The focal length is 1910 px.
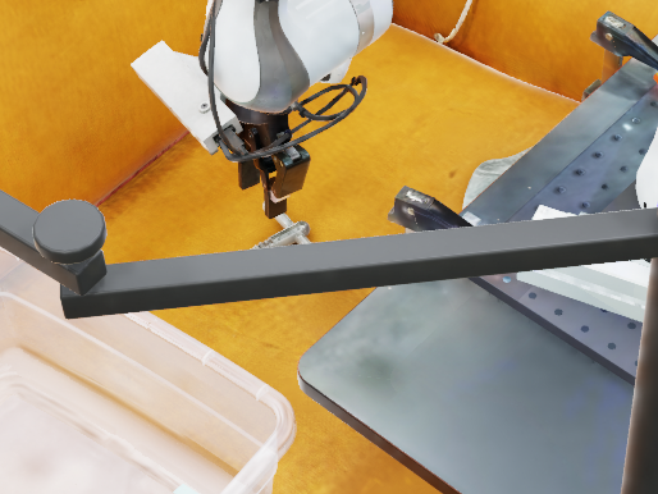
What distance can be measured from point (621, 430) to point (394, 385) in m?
0.173

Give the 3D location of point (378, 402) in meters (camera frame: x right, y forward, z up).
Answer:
(0.037, 1.443, -0.117)

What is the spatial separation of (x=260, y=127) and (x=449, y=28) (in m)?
0.445

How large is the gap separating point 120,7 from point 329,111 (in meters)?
0.272

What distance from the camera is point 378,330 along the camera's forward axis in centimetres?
148.7

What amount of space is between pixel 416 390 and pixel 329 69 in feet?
1.039

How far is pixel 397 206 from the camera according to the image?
1.526 metres

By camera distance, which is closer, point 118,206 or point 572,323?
point 572,323

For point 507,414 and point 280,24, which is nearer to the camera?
point 507,414

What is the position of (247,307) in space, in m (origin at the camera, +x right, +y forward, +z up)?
(-0.081, 1.897, -0.060)

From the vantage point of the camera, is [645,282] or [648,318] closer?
[648,318]

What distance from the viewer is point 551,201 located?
1550mm

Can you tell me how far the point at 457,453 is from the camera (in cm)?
141.0

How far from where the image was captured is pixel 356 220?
6.451ft

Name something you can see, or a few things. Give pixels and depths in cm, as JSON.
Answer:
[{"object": "thin cable", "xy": [462, 18], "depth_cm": 210.7}]

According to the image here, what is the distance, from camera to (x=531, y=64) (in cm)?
211.6

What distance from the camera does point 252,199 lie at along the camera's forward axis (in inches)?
78.79

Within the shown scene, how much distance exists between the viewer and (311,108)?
208.7cm
